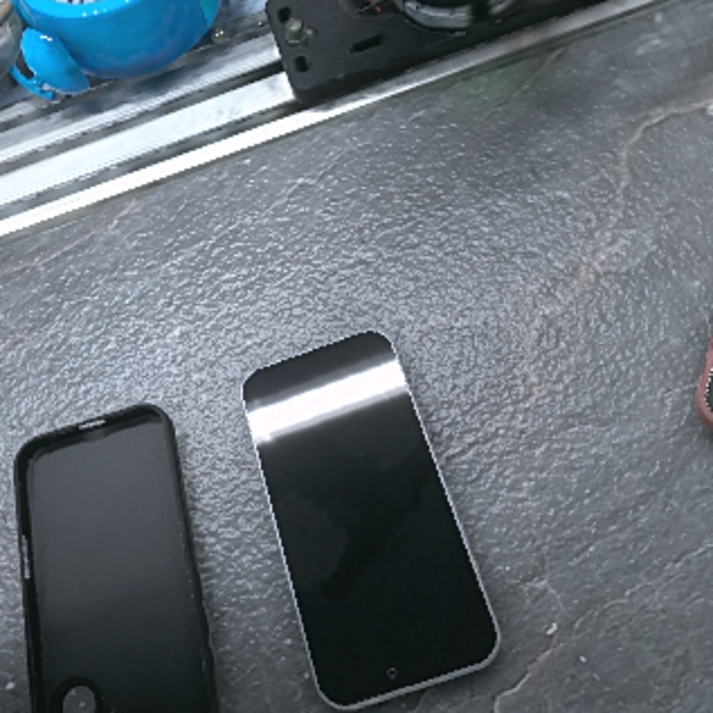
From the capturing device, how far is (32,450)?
37.6 centimetres

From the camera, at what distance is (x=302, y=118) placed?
1.417 ft

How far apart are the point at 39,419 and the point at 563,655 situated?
0.252 metres

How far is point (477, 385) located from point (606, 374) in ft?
0.171

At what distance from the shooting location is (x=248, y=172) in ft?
1.390

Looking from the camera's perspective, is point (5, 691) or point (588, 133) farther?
point (588, 133)

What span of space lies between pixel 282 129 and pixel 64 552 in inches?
9.18

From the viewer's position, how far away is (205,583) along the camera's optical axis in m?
0.340

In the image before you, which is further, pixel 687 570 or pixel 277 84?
pixel 277 84

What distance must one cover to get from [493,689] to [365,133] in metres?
0.264

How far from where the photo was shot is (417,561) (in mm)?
320

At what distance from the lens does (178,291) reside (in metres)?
0.401

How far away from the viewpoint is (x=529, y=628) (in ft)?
1.026

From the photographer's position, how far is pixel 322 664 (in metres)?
0.309

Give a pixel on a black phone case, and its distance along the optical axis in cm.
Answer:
(158,653), 32.9 cm

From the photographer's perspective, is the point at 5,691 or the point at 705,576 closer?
the point at 705,576

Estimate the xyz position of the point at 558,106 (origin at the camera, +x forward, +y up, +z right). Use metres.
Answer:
(0.407, 0.119, 0.096)

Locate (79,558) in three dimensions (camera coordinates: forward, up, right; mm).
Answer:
(352, -87, -119)
